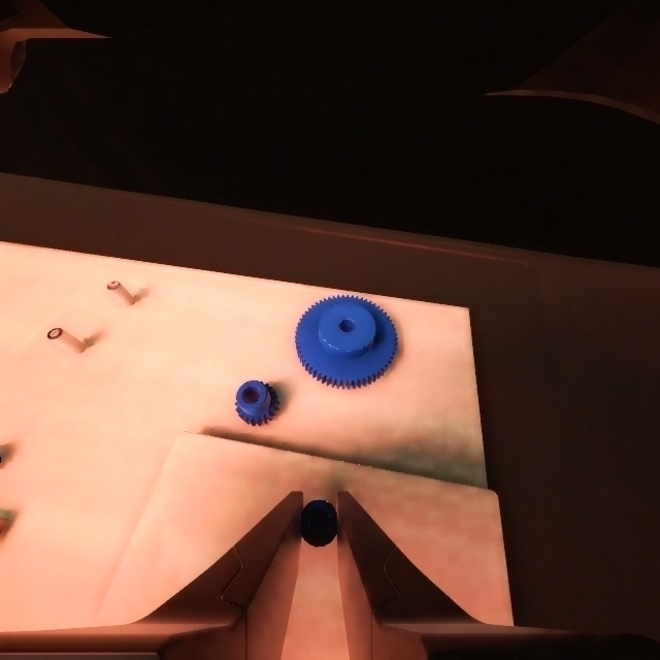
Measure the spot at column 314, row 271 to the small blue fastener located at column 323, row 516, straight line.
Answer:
165 millimetres
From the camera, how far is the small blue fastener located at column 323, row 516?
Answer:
93 millimetres
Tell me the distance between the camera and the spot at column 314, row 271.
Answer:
218 millimetres
